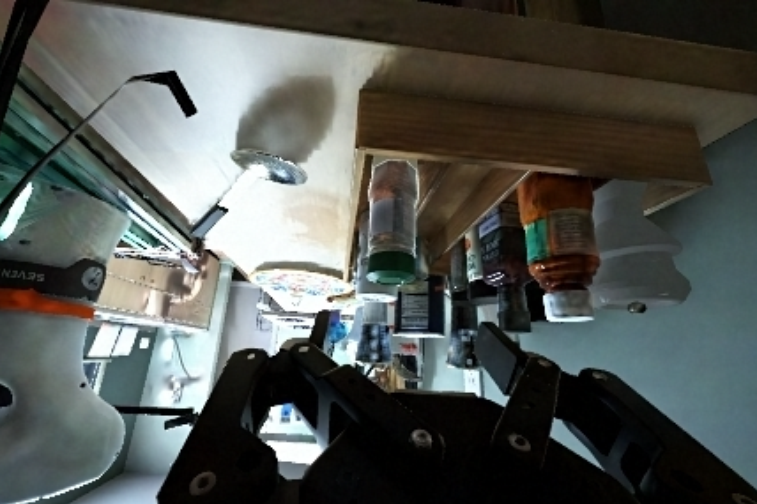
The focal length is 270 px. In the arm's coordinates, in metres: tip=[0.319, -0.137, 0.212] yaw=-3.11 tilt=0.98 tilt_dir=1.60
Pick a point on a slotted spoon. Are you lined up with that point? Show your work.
Slotted spoon: at (296, 179)
Going straight down, the gripper lands at: (403, 120)
Offset right in the image ≈ -0.093 m
Offset up in the image ≈ -0.070 m
Image right, in the arm's axes = (cos(yaw), sin(yaw)) = (cos(-3.11), sin(-3.11)) = (-1.000, -0.032)
Image up, in the arm's axes = (-sin(yaw), cos(yaw)) = (0.032, -1.000)
Move = offset right * image right + offset up * image up = -0.093 * (-1.000, -0.032) + (-0.070) * (0.032, -1.000) = (0.091, 0.073) m
Target = tip + move = (0.319, -0.137) + (0.091, 0.073) = (0.410, -0.064) m
Distance to move = sqrt(0.091^2 + 0.073^2) = 0.117 m
Lined up (within 0.02 m)? 0.117 >= 0.02, so no
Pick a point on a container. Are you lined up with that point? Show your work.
Container: at (389, 211)
Going straight down, the gripper lands at: (403, 120)
Offset right in the image ≈ -0.005 m
Offset up in the image ≈ -0.027 m
Image right, in the arm's axes = (cos(yaw), sin(yaw)) = (cos(-3.11), sin(-3.11)) = (-1.000, -0.032)
Image up, in the arm's axes = (-sin(yaw), cos(yaw)) = (0.032, -1.000)
Move = offset right * image right + offset up * image up = -0.005 * (-1.000, -0.032) + (-0.027) * (0.032, -1.000) = (0.004, 0.027) m
Target = tip + move = (0.319, -0.137) + (0.004, 0.027) = (0.323, -0.110) m
Distance to move = sqrt(0.004^2 + 0.027^2) = 0.027 m
Lined up (within 0.02 m)? 0.027 >= 0.02, so no
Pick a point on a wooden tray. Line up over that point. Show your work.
Wooden tray: at (458, 147)
Going straight down, the gripper lands at: (403, 120)
Offset right in the image ≈ 0.035 m
Offset up in the image ≈ 0.014 m, ignoring height (the point only appears below the landing spot because of the viewpoint)
Image right, in the arm's axes = (cos(yaw), sin(yaw)) = (cos(-3.11), sin(-3.11)) = (-1.000, -0.032)
Image up, in the arm's axes = (-sin(yaw), cos(yaw)) = (0.032, -1.000)
Move = offset right * image right + offset up * image up = 0.035 * (-1.000, -0.032) + 0.014 * (0.032, -1.000) = (-0.035, -0.015) m
Target = tip + move = (0.319, -0.137) + (-0.035, -0.015) = (0.284, -0.152) m
Distance to move = sqrt((-0.035)^2 + (-0.015)^2) = 0.038 m
Lined up before the move (within 0.02 m)? 0.038 >= 0.02, so no
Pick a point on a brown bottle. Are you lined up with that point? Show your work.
Brown bottle: at (570, 206)
Going straight down, the gripper lands at: (403, 120)
Offset right in the image ≈ 0.124 m
Offset up in the image ≈ -0.001 m
Image right, in the arm's axes = (cos(yaw), sin(yaw)) = (cos(-3.11), sin(-3.11)) = (-1.000, -0.032)
Image up, in the arm's axes = (-sin(yaw), cos(yaw)) = (0.032, -1.000)
Move = offset right * image right + offset up * image up = 0.124 * (-1.000, -0.032) + (-0.001) * (0.032, -1.000) = (-0.124, -0.003) m
Target = tip + move = (0.319, -0.137) + (-0.124, -0.003) = (0.195, -0.140) m
Distance to move = sqrt((-0.124)^2 + (-0.003)^2) = 0.124 m
Lined up (within 0.02 m)? 0.124 >= 0.02, so no
